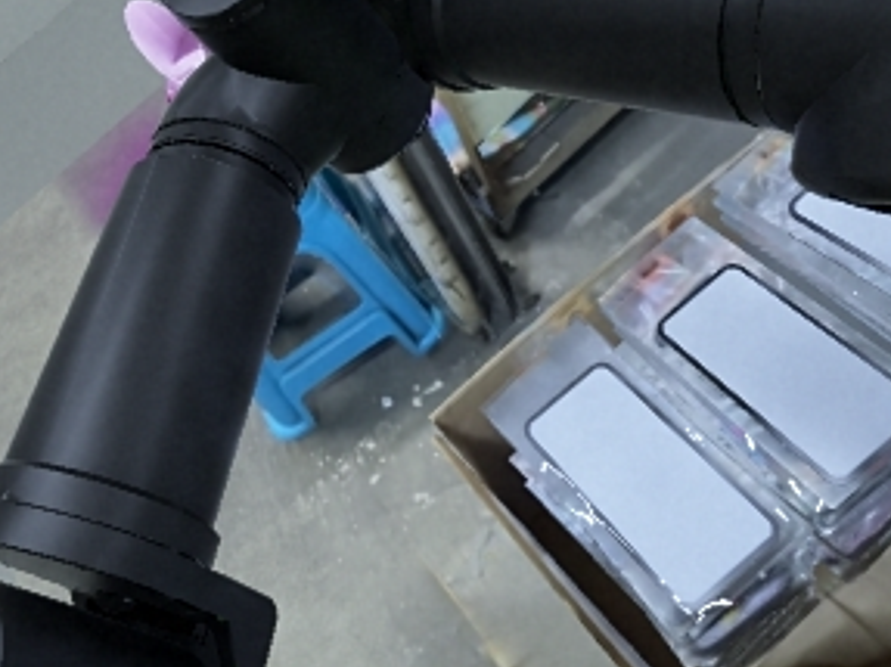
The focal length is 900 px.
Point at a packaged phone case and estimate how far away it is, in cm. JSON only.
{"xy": [700, 299], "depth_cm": 64.1}
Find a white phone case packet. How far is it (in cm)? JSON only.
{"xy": [724, 525], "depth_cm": 54.8}
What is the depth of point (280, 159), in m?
0.40
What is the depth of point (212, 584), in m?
0.33
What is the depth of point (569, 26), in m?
0.31
